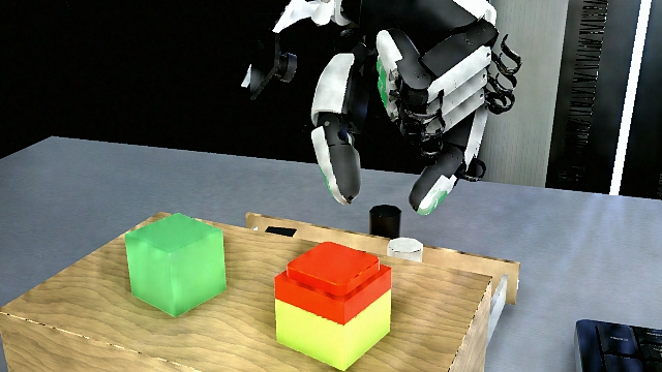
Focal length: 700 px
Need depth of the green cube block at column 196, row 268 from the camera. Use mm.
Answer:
287 millimeters.
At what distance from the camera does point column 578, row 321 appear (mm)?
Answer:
381 millimeters.
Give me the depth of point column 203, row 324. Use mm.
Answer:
280 millimeters.
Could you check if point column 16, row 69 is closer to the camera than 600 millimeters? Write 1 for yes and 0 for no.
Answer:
0
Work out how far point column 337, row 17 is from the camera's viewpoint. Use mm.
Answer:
491 millimeters.
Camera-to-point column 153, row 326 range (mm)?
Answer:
280 millimeters.
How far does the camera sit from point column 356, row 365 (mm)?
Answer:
255 millimeters.
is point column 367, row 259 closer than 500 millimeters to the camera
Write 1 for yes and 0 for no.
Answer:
1
